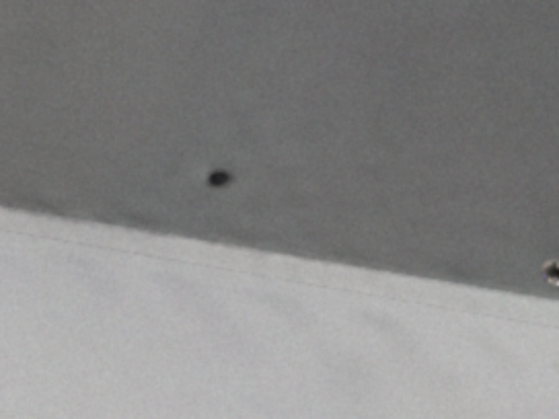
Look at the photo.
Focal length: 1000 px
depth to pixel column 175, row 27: 29.5 cm
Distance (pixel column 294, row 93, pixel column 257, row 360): 7.1 cm
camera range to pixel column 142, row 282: 24.8 cm
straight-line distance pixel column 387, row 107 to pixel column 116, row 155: 7.0 cm
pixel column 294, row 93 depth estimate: 26.6 cm
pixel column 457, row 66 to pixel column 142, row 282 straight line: 10.1 cm
